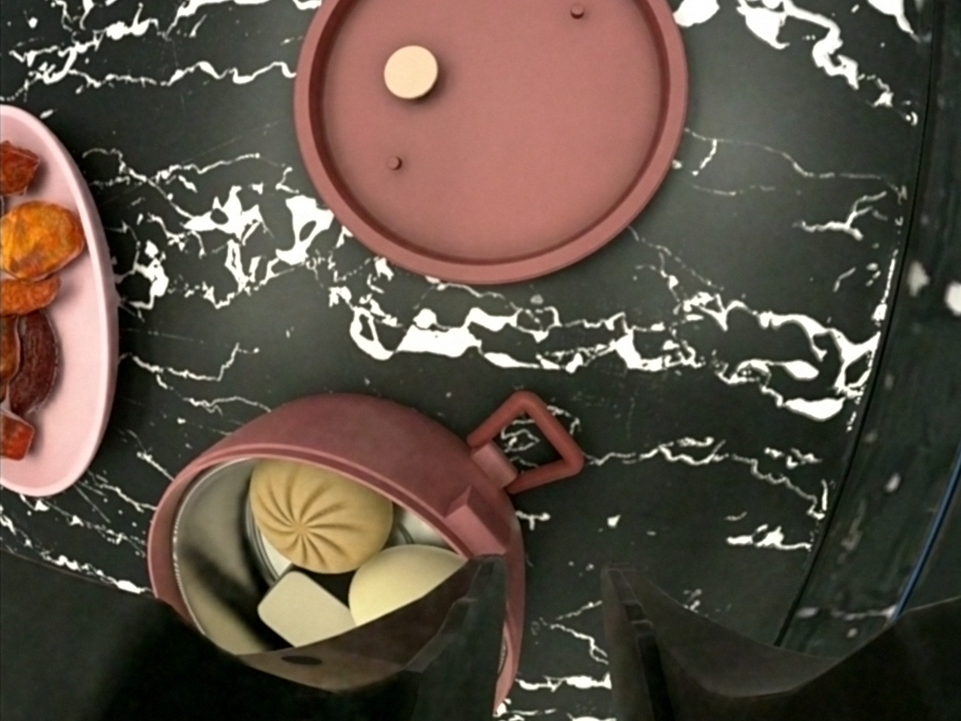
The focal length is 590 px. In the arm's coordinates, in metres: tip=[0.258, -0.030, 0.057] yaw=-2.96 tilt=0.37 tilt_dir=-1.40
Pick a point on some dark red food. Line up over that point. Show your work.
Dark red food: pixel (42, 367)
Spot straight below the gripper: (554, 399)
Offset right in the picture ≈ -0.251 m
Offset up in the picture ≈ 0.008 m
Picture right, in the arm's axes = (cos(yaw), sin(yaw)) = (cos(-2.96), sin(-2.96)) = (-0.984, -0.181)
Picture up, in the arm's axes = (-sin(yaw), cos(yaw)) = (0.181, -0.984)
Move = offset right · picture right + offset up · picture up = -0.251 · (-0.984, -0.181) + 0.008 · (0.181, -0.984) = (0.248, 0.038) m
Goal = tip + move = (0.258, -0.030) + (0.248, 0.038) = (0.506, 0.008) m
Distance to move = √(0.248² + 0.038²) = 0.251 m
Lined up to begin with (within 0.02 m)? 0.251 ≥ 0.02, so no
